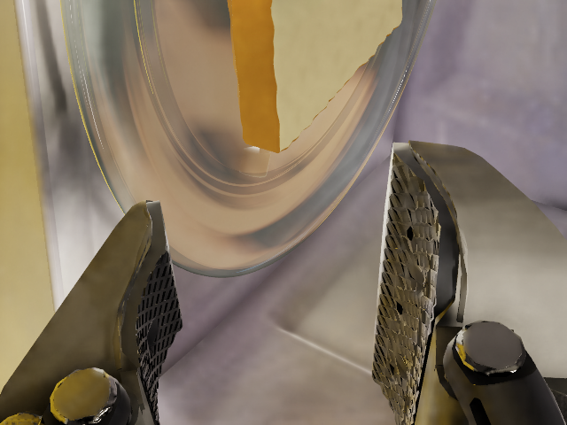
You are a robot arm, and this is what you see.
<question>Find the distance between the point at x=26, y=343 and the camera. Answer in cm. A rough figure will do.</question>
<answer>Approx. 19 cm.</answer>
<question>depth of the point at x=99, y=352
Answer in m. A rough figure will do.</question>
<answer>Approx. 0.10 m.</answer>
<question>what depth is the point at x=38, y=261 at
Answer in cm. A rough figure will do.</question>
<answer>Approx. 17 cm.</answer>
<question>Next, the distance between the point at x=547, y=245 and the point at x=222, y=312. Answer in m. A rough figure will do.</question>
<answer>Approx. 0.18 m.</answer>
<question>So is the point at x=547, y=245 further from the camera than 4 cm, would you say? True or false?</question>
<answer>True.</answer>
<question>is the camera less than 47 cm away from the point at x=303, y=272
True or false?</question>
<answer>True.</answer>
